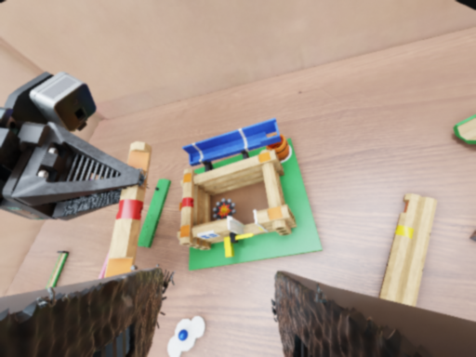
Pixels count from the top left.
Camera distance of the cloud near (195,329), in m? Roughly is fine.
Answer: 0.34
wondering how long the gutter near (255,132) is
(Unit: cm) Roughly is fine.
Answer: 19
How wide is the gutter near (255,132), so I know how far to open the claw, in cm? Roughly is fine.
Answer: 4
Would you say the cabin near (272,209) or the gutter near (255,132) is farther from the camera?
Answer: gutter
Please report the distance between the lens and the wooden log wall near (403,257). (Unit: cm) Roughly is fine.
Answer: 26
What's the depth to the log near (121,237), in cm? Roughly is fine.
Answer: 17
